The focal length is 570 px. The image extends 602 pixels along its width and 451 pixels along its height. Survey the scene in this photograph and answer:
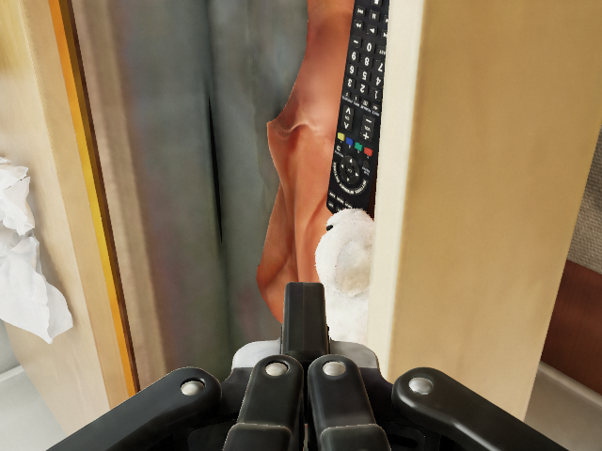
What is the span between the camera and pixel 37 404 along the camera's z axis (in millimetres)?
1011

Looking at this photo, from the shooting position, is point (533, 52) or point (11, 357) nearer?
point (533, 52)

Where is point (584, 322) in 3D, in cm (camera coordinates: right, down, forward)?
(50.1, 17.2, 100.9)

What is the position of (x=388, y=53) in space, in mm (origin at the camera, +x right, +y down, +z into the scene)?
(35, -69, 229)

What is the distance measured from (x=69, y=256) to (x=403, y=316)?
0.348 metres

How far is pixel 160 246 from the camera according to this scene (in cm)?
68.7

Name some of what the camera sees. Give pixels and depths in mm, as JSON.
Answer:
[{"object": "crumpled white tissue", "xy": [20, 209], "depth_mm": 530}]

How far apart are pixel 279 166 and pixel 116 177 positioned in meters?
0.182

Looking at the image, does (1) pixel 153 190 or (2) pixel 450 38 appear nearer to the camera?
(2) pixel 450 38

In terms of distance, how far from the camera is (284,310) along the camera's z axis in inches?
6.14

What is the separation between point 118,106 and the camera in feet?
1.926

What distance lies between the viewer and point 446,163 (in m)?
0.261

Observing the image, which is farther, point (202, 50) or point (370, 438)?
point (202, 50)

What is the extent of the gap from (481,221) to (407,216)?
0.232 feet

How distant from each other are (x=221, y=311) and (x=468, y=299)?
1.698 ft

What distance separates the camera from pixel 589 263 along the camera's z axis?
95.5 cm

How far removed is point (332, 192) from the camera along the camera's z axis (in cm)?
50.2

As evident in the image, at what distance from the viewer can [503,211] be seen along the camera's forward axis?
1.051 feet
